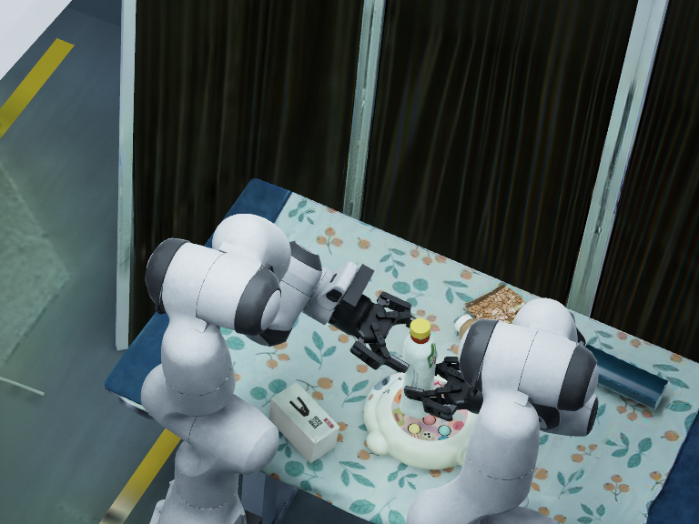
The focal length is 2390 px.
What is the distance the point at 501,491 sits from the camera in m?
3.71

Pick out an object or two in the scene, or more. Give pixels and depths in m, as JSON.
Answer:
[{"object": "dark teal case", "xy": [648, 385], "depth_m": 4.498}, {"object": "white box", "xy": [295, 403], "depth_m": 4.354}]

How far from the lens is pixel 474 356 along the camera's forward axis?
367.0 cm

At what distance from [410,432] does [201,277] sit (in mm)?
803

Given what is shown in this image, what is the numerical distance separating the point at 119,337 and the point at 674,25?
150.4cm

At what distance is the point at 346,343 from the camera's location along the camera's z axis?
4525 mm

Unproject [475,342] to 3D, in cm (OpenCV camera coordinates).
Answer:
(19.4, 12.4, 367.2)

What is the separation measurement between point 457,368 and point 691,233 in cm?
81.7

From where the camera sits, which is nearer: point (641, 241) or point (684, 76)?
point (684, 76)

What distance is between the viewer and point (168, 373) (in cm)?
374.8

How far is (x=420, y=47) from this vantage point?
4817mm

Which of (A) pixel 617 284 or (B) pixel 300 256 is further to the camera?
(A) pixel 617 284

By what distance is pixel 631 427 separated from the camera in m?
4.45

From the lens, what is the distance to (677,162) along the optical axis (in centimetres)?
478.4

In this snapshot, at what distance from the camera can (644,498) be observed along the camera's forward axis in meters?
4.35

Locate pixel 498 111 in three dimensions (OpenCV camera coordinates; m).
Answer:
(0.306, -0.309, 4.904)

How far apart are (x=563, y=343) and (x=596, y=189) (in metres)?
1.37

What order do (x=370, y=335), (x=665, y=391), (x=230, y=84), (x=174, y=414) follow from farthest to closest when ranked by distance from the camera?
(x=230, y=84) → (x=665, y=391) → (x=370, y=335) → (x=174, y=414)
